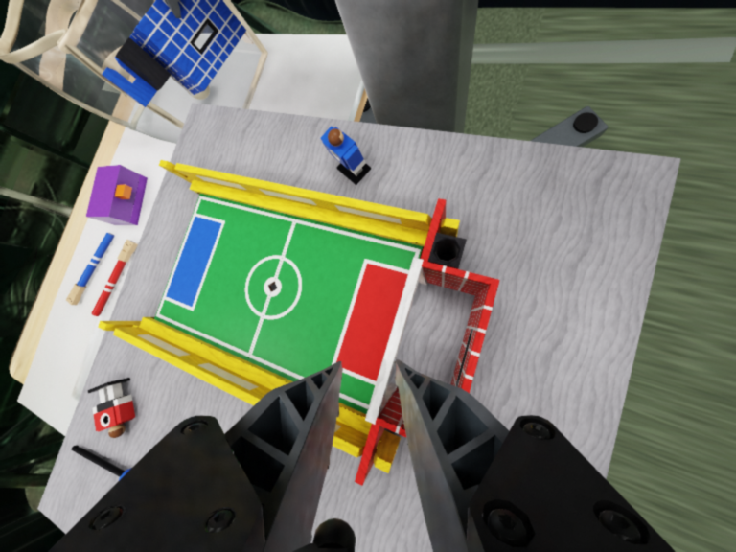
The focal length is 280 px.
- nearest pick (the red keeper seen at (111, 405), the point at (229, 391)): point at (229, 391)
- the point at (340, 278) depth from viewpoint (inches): 9
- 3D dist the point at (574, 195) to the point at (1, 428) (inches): 82
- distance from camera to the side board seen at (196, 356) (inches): 9
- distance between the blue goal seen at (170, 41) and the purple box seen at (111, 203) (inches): 13
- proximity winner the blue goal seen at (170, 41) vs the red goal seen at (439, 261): red goal
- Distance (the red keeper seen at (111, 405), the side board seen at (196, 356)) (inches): 4
